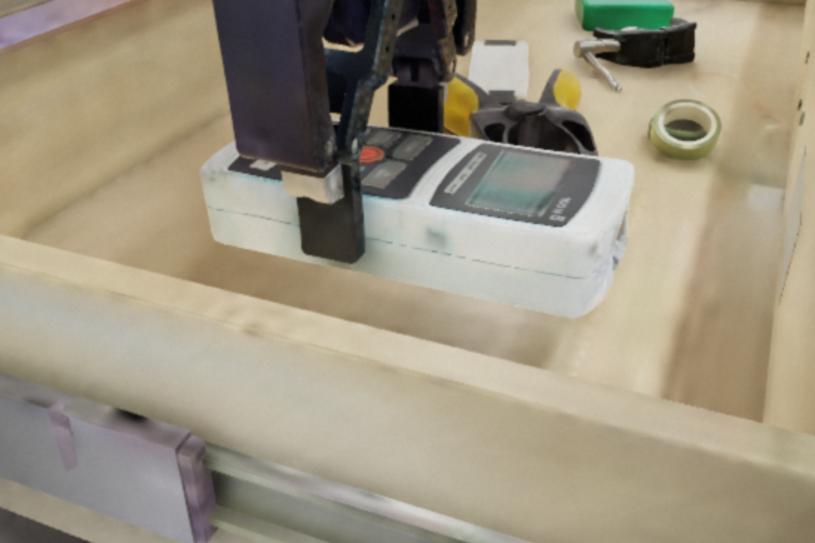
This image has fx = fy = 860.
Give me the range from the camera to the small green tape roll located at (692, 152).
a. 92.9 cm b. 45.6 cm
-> b
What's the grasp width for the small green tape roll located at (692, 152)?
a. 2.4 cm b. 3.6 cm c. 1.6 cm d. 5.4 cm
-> b
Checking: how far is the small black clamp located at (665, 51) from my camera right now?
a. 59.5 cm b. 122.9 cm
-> a
